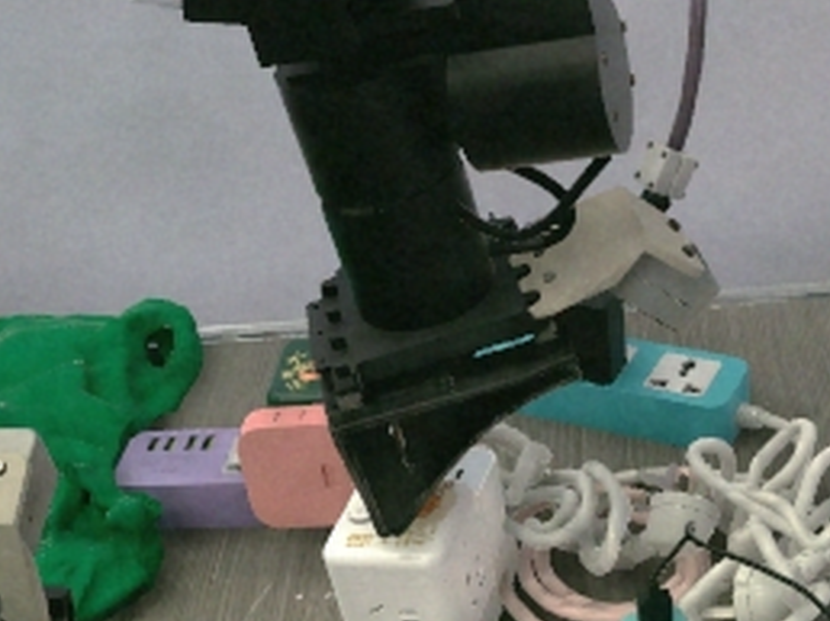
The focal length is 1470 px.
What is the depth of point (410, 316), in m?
0.557
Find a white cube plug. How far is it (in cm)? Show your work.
Location: (384, 600)
Opposite edges: (331, 580), (491, 563)
Apparent span = √((491 − 331)² + (580 − 563)²) = 161 px
Actual span ≈ 7.5 cm
Distance from the camera = focal length × actual span / apparent span = 1470 × 7.5 / 161 = 68.5 cm
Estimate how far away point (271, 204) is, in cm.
100.3
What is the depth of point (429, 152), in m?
0.525
